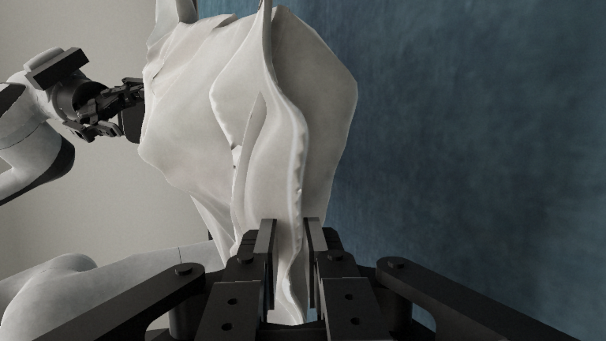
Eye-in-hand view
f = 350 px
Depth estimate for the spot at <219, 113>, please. It's about 16.1 centimeters away.
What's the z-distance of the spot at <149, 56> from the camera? The spot at <149, 56> sits about 34.2 centimeters away.
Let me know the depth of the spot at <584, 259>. It's about 16.4 centimeters away.
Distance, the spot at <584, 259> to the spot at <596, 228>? Estimated: 1.6 centimeters.
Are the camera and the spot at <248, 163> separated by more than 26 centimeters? Nope.
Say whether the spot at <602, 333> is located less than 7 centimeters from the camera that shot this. Nope.
